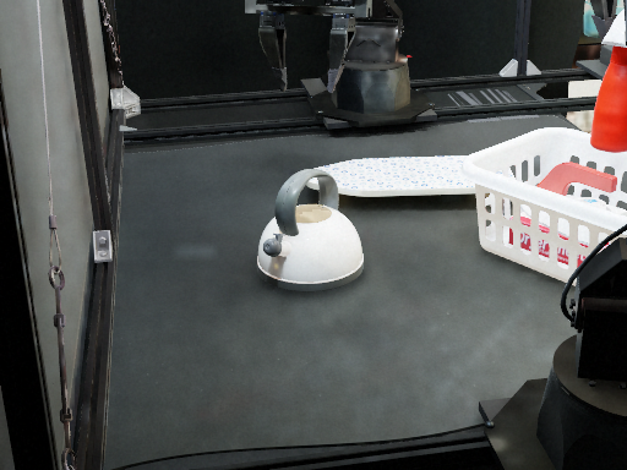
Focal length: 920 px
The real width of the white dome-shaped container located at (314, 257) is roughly 106 millimetres.
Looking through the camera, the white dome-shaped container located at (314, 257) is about 1010 millimetres away.
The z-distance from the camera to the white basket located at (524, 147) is 1129 millimetres.
